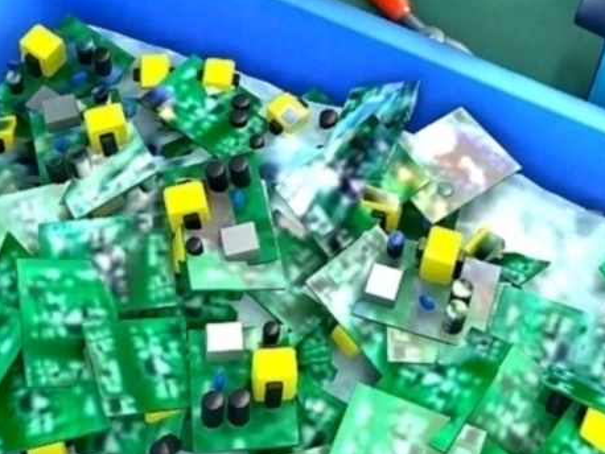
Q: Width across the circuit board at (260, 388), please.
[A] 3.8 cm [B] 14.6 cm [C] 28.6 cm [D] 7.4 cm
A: A
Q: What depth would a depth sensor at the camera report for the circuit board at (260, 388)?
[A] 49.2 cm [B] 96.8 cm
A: A
